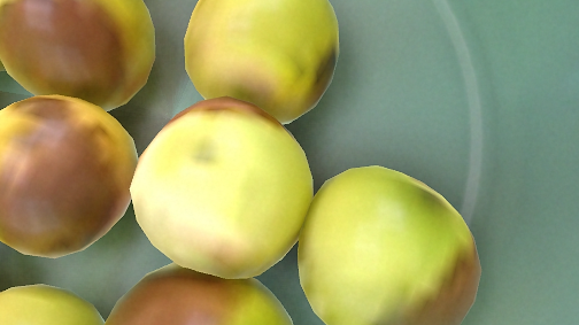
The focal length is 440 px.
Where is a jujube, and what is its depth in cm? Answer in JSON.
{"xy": [198, 185], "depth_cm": 9.3}
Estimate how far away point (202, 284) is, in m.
0.100
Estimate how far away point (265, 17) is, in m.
0.102
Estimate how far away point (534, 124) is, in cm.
11.0
